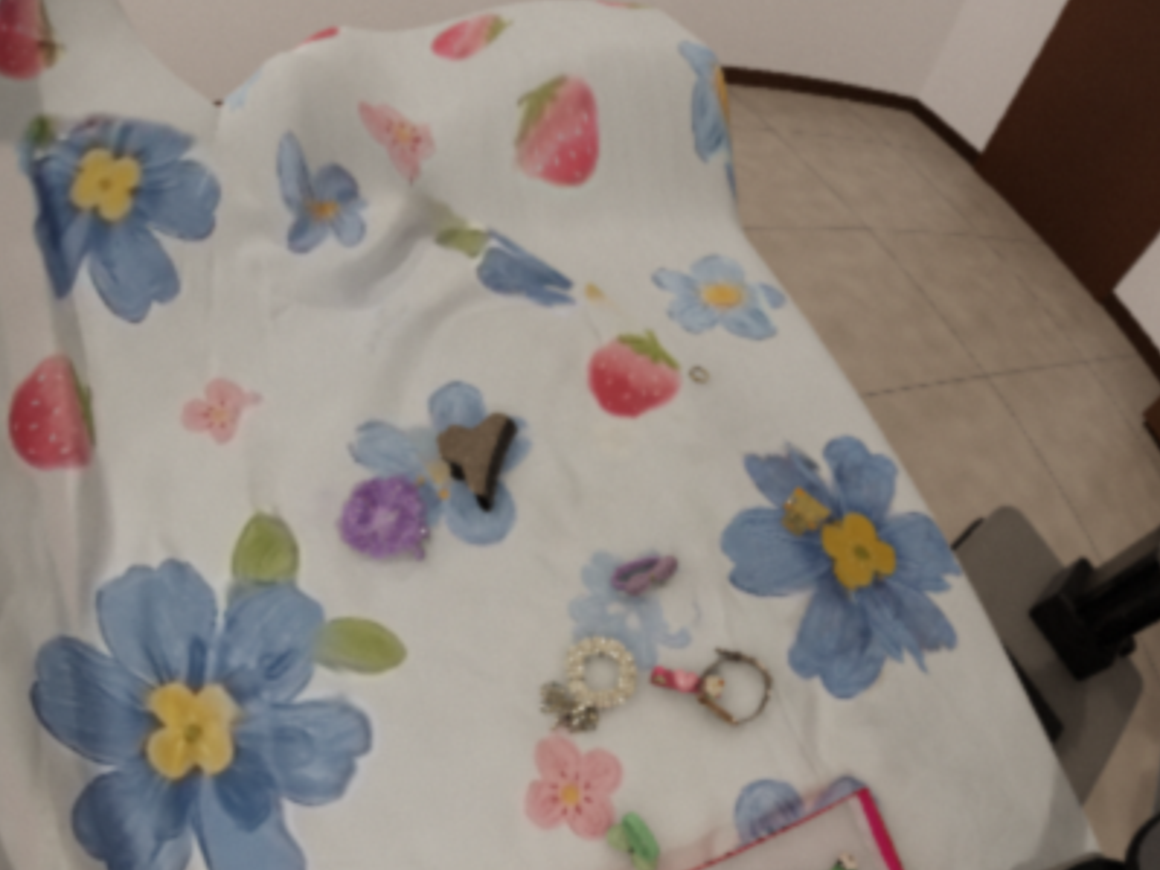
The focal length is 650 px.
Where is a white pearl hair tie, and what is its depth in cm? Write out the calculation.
Position in the image: (611, 696)
Edge pixels: (555, 716), (625, 647)
Apparent size = √((625 − 555)² + (716 − 647)²) = 98 px
True size ≈ 7.9 cm
Distance from the camera = focal length × true size / apparent size = 650 × 7.9 / 98 = 52.4 cm
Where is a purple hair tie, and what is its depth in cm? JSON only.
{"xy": [376, 525], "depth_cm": 52.6}
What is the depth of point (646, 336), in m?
0.702
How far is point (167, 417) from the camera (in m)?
0.513
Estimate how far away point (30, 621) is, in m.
0.324
